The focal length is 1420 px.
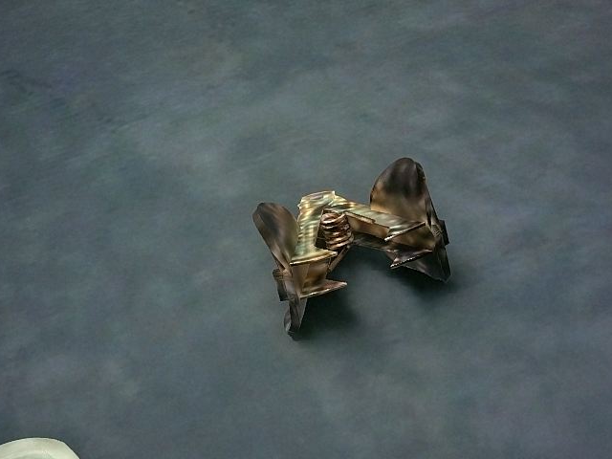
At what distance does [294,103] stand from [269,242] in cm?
11.5

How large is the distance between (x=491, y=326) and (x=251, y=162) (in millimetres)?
109

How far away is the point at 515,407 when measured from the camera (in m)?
0.31

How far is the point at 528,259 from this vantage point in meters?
0.35

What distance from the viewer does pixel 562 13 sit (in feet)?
1.48

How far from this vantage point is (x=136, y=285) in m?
0.37

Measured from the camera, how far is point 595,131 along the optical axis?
0.39m

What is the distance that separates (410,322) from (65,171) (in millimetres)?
139

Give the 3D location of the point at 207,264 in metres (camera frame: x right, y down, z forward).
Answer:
(-0.026, 0.009, 0.373)

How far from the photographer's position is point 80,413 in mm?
332

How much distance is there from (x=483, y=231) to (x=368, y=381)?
0.06 m

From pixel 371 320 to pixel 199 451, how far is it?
2.16 inches

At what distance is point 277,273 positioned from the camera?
32.9 cm

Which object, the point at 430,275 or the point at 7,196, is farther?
the point at 7,196

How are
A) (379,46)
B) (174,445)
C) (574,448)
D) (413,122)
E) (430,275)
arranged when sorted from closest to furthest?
(574,448), (174,445), (430,275), (413,122), (379,46)

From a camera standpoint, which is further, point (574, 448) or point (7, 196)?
point (7, 196)

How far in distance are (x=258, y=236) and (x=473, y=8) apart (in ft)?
0.44

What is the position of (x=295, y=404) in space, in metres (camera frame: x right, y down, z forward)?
(-0.002, 0.039, 0.321)

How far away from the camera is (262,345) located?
340mm

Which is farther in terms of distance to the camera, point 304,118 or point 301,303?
point 304,118

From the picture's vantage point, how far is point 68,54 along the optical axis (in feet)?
1.62

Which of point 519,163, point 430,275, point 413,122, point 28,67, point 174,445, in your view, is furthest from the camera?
point 28,67

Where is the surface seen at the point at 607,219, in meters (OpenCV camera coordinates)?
(0.076, -0.003, 0.356)
